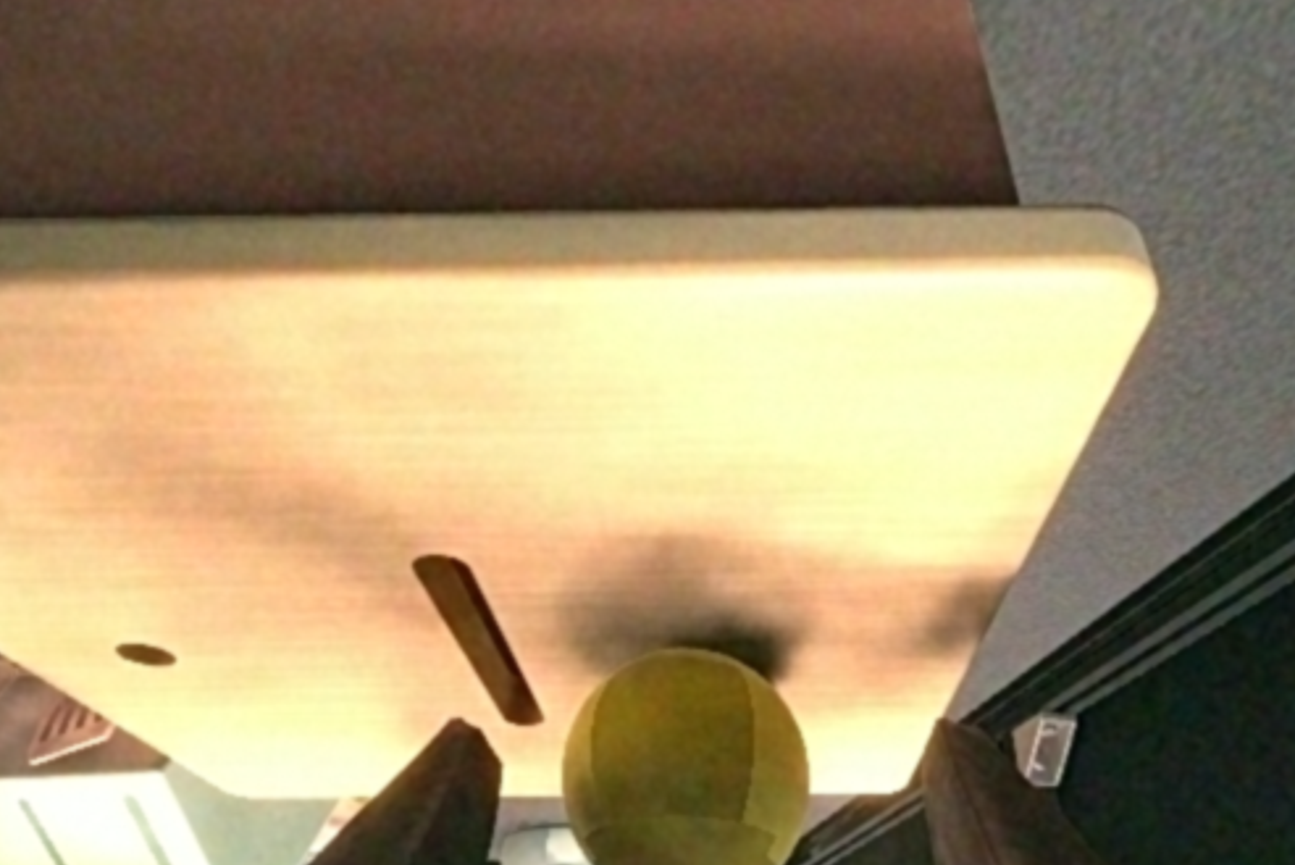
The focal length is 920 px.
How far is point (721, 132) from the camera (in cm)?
10.0
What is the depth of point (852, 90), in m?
0.103
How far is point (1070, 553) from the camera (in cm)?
32.8
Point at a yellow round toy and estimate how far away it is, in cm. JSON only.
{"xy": [679, 763], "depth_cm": 11.2}
